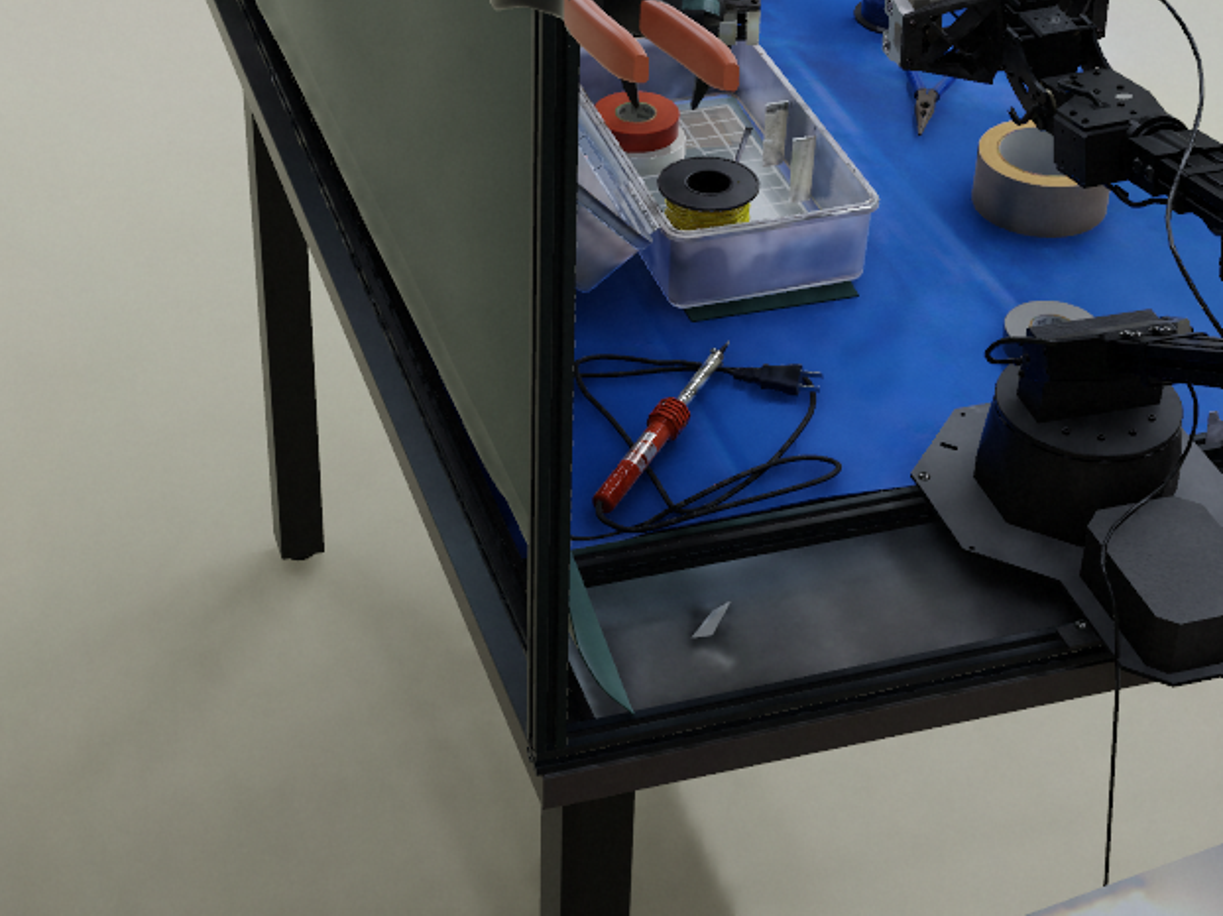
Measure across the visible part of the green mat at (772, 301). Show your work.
Physical size ≈ 13.9 cm
Edge pixels: (687, 316), (855, 288)
Size in the image = √((855 − 687)² + (316 − 288)²) = 170 px
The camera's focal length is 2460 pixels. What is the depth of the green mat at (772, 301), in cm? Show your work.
Distance from the camera = focal length × physical size / size in the image = 2460 × 13.9 / 170 = 201.1 cm
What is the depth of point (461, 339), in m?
1.60
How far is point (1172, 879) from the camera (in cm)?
146.4
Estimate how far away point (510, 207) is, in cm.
140.6
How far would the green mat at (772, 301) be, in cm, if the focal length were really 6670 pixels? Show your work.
Distance from the camera = focal length × physical size / size in the image = 6670 × 13.9 / 170 = 545.4 cm
